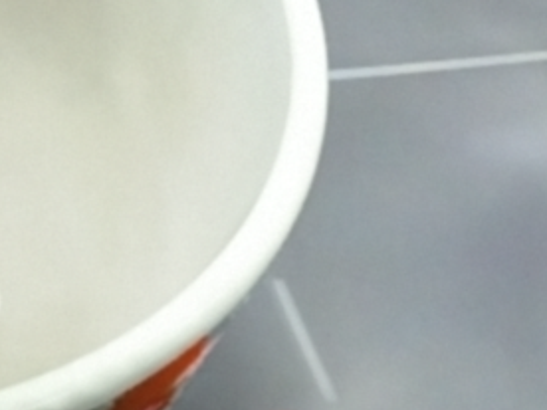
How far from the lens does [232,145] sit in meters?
0.153

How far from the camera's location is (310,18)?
5.54 inches

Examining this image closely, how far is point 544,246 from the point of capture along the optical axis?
0.264 m

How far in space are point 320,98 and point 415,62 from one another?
0.154 m

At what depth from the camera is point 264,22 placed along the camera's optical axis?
0.148 metres

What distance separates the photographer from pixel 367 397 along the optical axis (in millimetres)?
227

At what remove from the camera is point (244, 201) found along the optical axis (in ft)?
0.453

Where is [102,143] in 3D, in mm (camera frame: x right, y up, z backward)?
(-26, 9, -190)

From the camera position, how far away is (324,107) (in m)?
0.133

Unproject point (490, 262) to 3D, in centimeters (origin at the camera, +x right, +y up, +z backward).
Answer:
(4.6, -1.2, -25.7)

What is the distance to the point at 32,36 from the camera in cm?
19.4

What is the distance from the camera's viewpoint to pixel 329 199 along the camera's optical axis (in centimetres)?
25.3

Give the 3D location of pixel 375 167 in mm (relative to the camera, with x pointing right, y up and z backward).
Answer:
(22, 8, -262)
